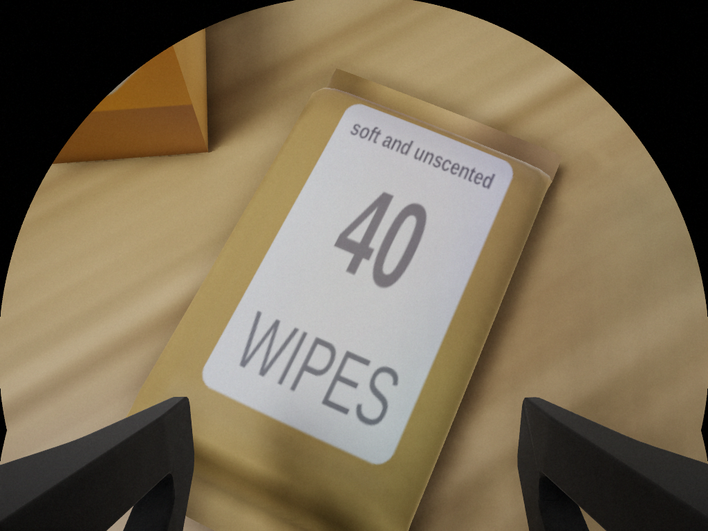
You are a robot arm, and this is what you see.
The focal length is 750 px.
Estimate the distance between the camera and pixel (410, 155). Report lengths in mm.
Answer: 197 millimetres
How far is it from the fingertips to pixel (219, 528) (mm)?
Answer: 60 millimetres
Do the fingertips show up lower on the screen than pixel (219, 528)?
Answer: no
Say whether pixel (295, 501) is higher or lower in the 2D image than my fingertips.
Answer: lower
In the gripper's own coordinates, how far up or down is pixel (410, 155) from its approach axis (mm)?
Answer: up 30 millimetres
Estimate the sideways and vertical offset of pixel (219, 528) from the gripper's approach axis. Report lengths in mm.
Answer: left 31 millimetres, then down 44 millimetres
